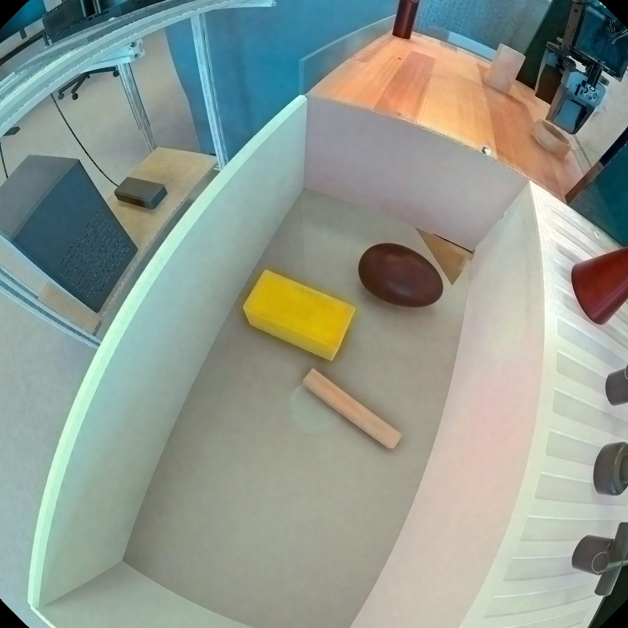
- The dark red cylinder @ <410, 9> farther than the yellow block @ <286, 316> by?
- 5.5 centimeters
- Depth-wise, the spot at <58, 160> or the thin light wooden stick @ <319, 384>: which comes first?
- the thin light wooden stick @ <319, 384>
- depth from camera for the pale wooden ring @ <555, 147>
- 16.2 centimeters
- What's the range from the camera to the spot at <61, 376>?
- 56.9 centimeters
- Can you estimate how far the pale wooden ring @ <555, 147> is from the yellow block @ <286, 316>?
- 26.9 centimeters
- 12 centimeters: is the spot at <459, 112> farther than that from the camera? (yes/no)
- yes
